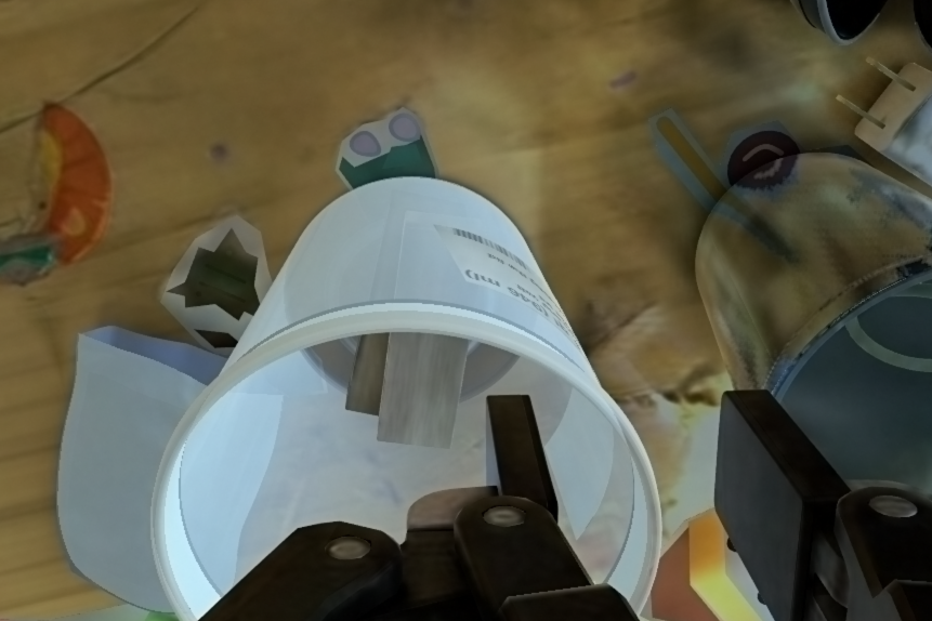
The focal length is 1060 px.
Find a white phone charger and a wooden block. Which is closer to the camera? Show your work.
White phone charger: at (913, 122), depth ≈ 30.0 cm
Wooden block: at (437, 381), depth ≈ 33.5 cm
Comparison: 30.0 < 33.5
Closer: white phone charger
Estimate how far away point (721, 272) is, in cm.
30.7
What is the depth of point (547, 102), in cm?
32.5
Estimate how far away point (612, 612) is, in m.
0.10
